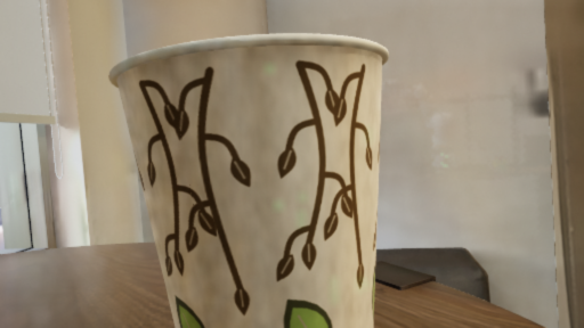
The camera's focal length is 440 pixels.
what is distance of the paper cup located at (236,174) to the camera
0.1 metres

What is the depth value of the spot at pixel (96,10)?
1.5 metres

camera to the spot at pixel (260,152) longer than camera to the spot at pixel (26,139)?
no

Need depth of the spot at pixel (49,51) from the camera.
1.4 metres

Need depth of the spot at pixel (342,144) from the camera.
0.1 metres

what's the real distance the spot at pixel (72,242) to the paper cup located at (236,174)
1.5 metres

